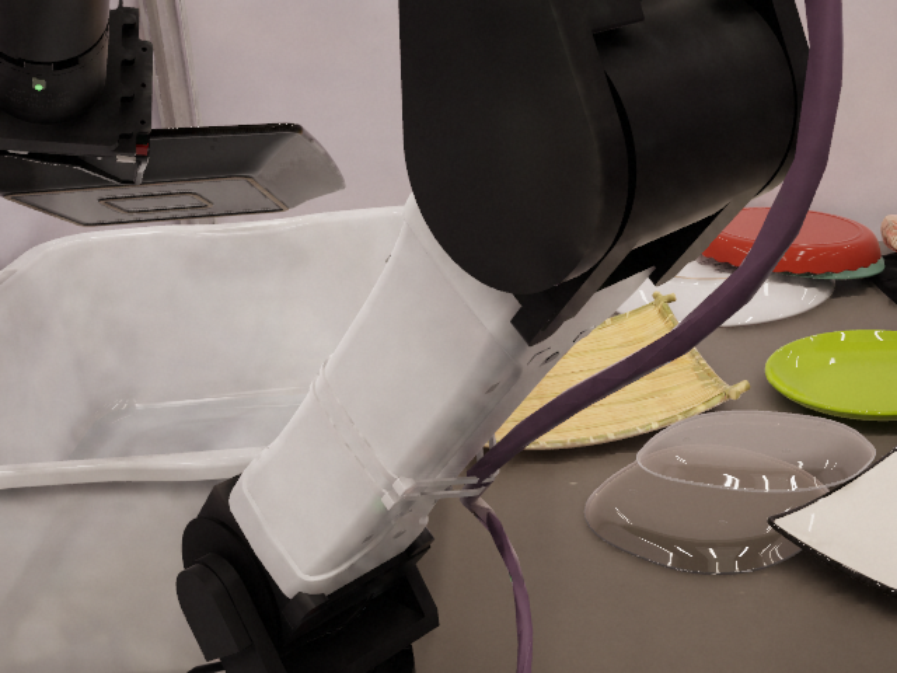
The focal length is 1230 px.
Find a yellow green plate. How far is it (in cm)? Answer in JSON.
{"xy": [826, 373], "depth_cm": 92.5}
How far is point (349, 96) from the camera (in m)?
1.219
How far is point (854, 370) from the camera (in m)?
0.924
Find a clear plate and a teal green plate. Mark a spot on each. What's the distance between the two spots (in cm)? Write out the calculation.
Clear plate: at (789, 456), depth ~ 74.4 cm
Teal green plate: at (841, 275), depth ~ 106.9 cm
Gap in the image plane ~ 18.5 cm
Depth gap = 106.9 - 74.4 = 32.5 cm
Distance = sqrt(gap in the image plane**2 + depth gap**2) = sqrt(18.5**2 + 32.5**2) = 37.4 cm
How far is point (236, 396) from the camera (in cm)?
98.8
